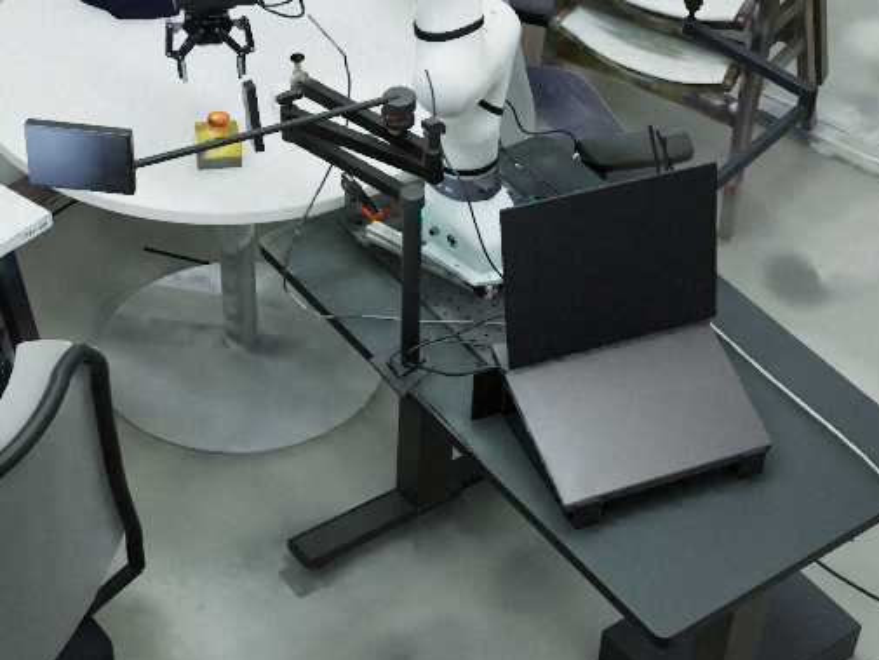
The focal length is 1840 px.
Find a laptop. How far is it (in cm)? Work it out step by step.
Position in the image: (578, 289)
Opposite edges: (588, 188), (654, 485)
Size in pixels = sqrt((654 - 588)**2 + (485 - 188)**2) = 304 px
True size ~ 44.0 cm
Depth = focal length * true size / size in pixels = 1840 * 44.0 / 304 = 266.3 cm
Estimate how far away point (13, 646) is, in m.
2.455
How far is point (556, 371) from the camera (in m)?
2.730
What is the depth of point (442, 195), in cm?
295.3
